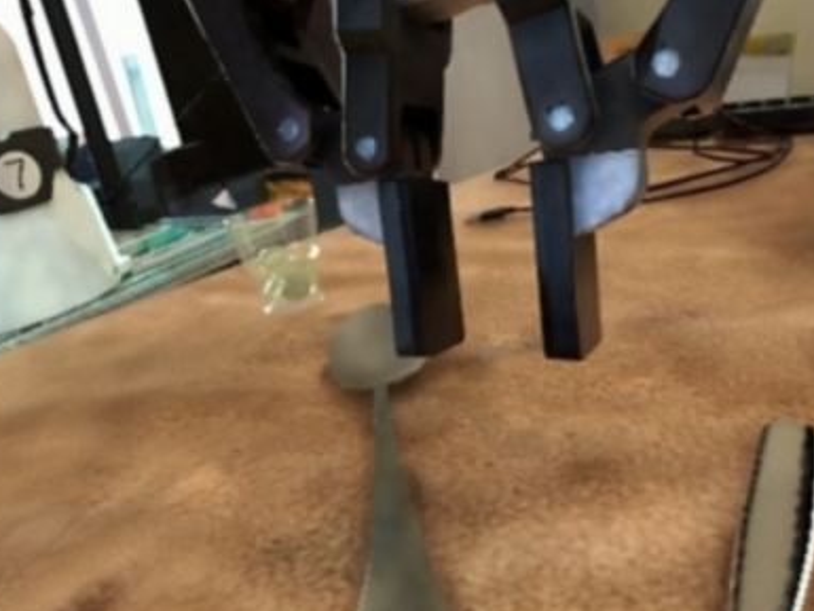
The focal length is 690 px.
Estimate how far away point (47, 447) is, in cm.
29.3
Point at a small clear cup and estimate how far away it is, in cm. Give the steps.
Location: (290, 271)
Endpoints: (245, 269), (318, 245)
Apparent span = sqrt((318 - 245)^2 + (269 - 245)^2) = 77 px
Actual span: about 4.2 cm
Distance = focal length * actual span / apparent span = 690 * 4.2 / 77 = 37.6 cm
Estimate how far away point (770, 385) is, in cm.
22.8
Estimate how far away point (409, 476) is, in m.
0.22
